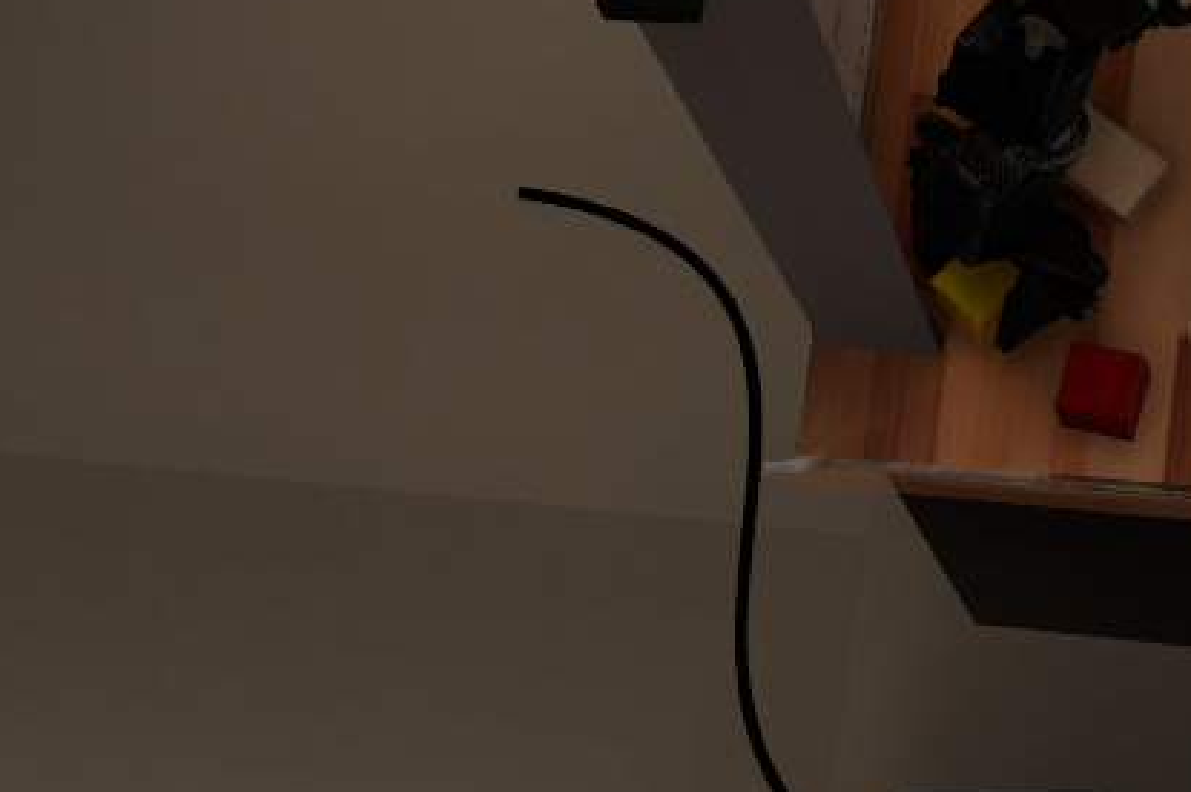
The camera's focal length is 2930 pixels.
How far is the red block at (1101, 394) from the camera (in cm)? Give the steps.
Physical size ≈ 3.5 cm
Opposite edges: (1092, 432), (1113, 349)
Size in pixels = √((1113 - 1092)² + (432 - 349)²) = 86 px
Depth = focal length × physical size / size in pixels = 2930 × 3.5 / 86 = 119.2 cm
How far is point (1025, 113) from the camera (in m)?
1.06
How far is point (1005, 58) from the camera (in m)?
1.04
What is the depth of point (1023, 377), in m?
1.19
